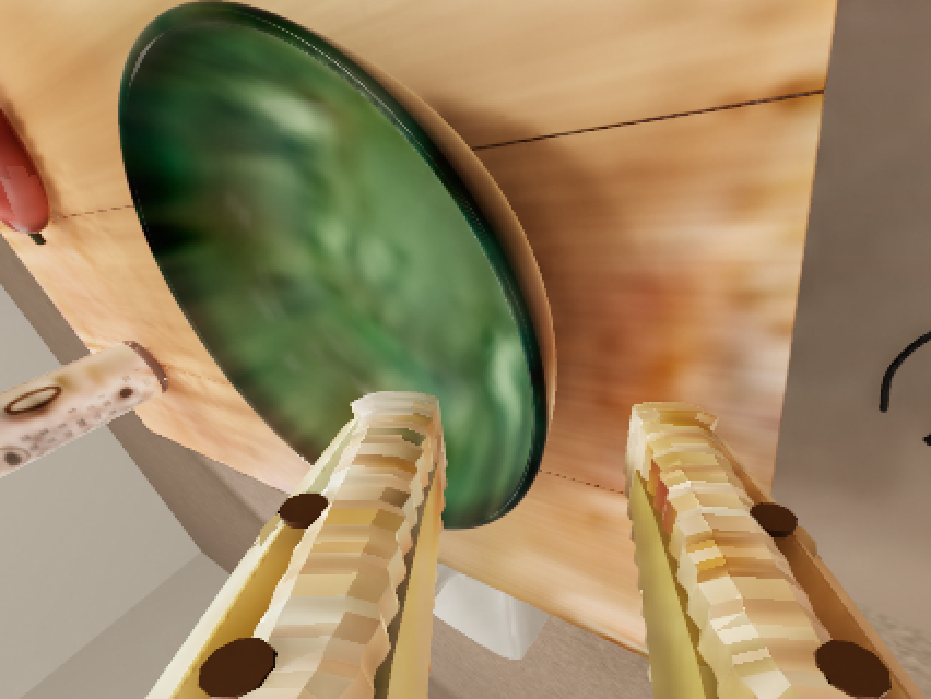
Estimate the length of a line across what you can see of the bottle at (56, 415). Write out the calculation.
Real size ≈ 6.5 cm
Edges: (37, 376), (69, 441)
Size in the image = sqrt((69 - 37)^2 + (441 - 376)^2) = 72 px
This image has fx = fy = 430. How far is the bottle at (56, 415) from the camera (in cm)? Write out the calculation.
Depth = focal length * real size / size in the image = 430 * 6.5 / 72 = 38.8 cm
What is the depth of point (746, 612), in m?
0.054
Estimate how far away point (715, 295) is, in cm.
13.8
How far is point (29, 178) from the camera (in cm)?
34.6
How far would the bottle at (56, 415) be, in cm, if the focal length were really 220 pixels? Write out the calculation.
Depth = focal length * real size / size in the image = 220 * 6.5 / 72 = 19.9 cm
